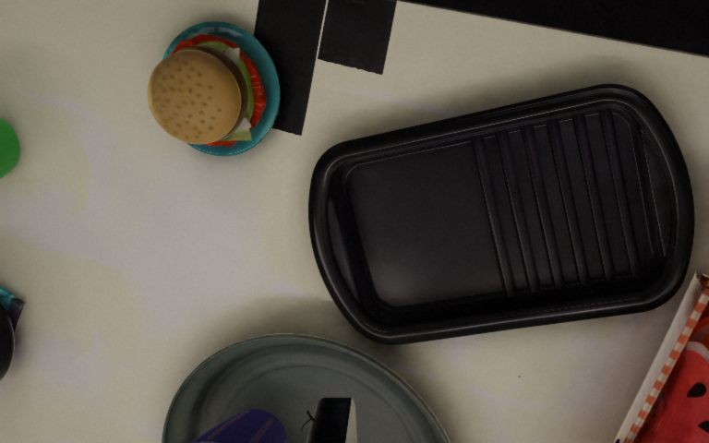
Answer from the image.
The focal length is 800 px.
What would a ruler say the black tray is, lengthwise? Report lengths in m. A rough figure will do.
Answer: about 0.26 m
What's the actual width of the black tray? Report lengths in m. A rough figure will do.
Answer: about 0.15 m
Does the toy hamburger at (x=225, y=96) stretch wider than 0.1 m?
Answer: nope
